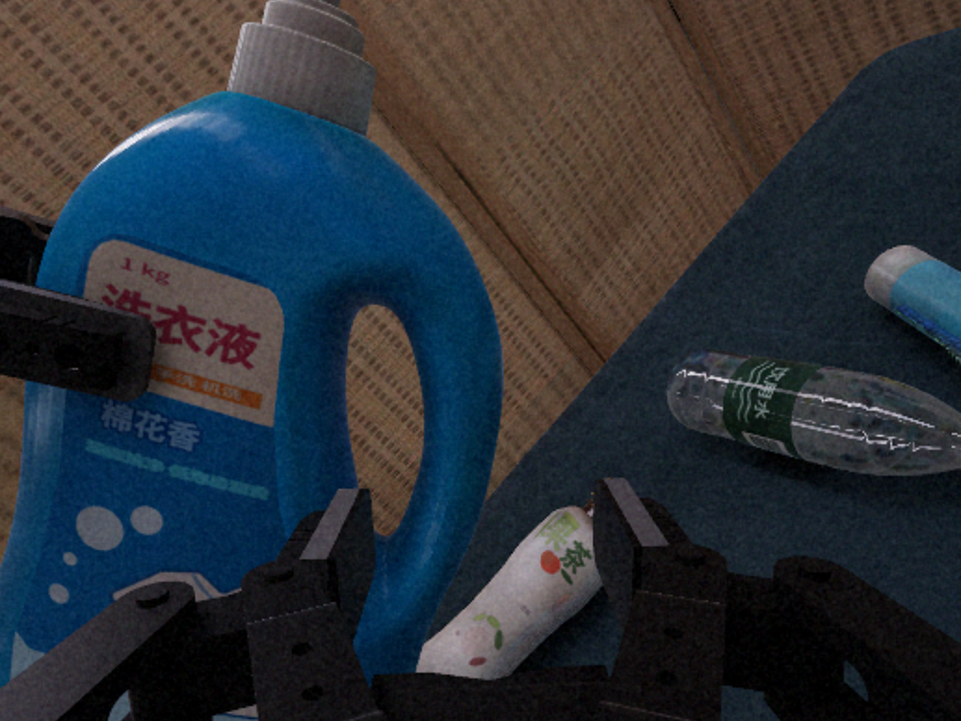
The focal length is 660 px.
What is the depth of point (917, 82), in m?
0.70
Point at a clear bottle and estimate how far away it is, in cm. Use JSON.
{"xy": [712, 404], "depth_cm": 47.7}
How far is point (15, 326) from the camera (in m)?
0.15
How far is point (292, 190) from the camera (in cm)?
16.0
